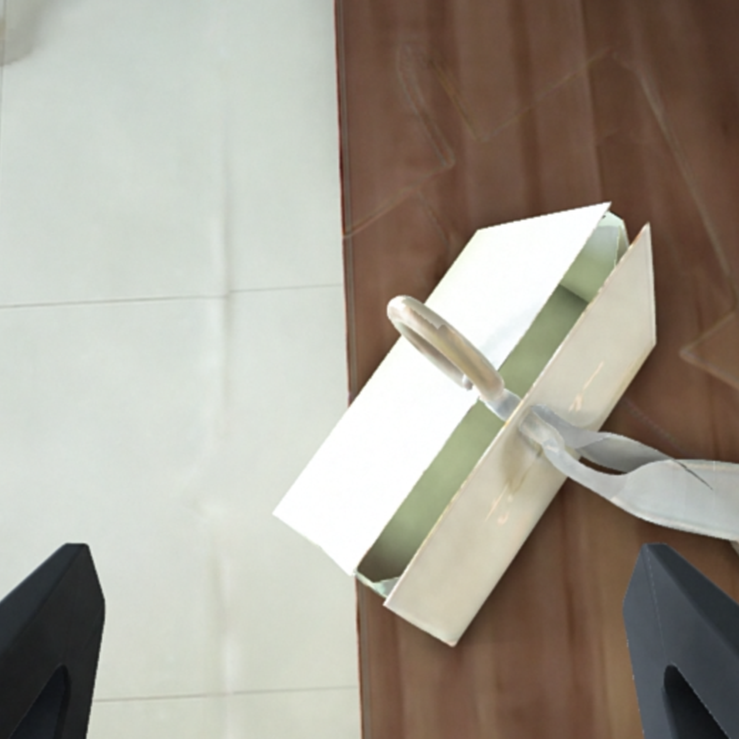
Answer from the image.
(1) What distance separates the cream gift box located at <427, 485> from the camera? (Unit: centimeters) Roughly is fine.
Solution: 28 centimeters
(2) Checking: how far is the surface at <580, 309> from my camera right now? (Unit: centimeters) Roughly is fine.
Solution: 29 centimeters
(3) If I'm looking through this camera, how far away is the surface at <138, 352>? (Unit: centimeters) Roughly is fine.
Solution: 122 centimeters
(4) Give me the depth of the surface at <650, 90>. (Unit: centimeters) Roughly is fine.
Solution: 31 centimeters
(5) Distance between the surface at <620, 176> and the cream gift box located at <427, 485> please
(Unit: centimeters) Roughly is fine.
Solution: 14 centimeters
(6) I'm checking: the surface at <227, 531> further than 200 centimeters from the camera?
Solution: no
